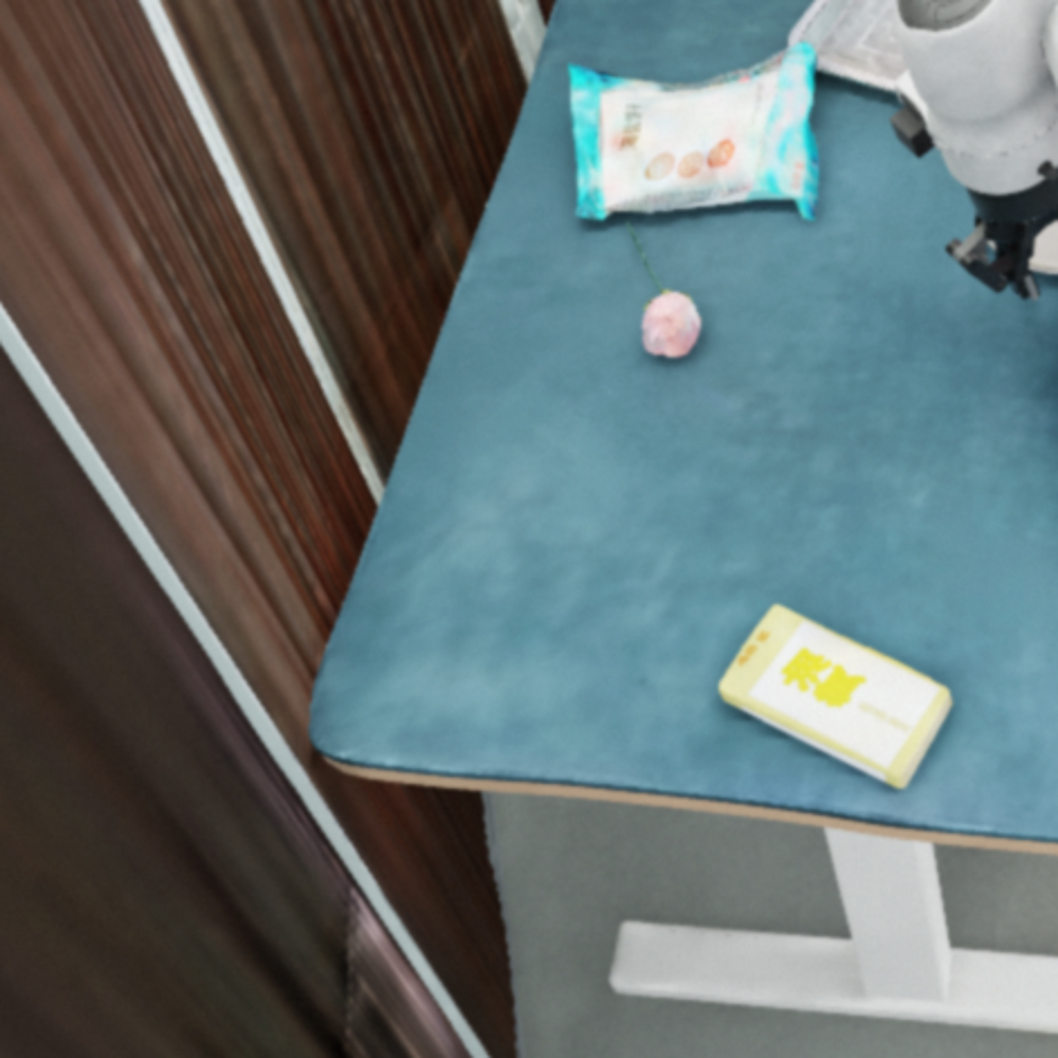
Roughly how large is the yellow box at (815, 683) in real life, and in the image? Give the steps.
Actual span ≈ 15.1 cm
Edge pixels: (742, 647), (932, 741)
Span in pixels = sqrt((932 - 742)^2 + (741 - 647)^2) = 212 px
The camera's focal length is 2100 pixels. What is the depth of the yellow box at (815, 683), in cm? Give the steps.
Distance = focal length * actual span / span in pixels = 2100 * 15.1 / 212 = 149.6 cm
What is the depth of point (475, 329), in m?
1.712
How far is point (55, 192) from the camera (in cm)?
118.3
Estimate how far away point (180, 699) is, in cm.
123.9
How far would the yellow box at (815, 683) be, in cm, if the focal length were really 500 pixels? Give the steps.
Distance = focal length * actual span / span in pixels = 500 * 15.1 / 212 = 35.6 cm
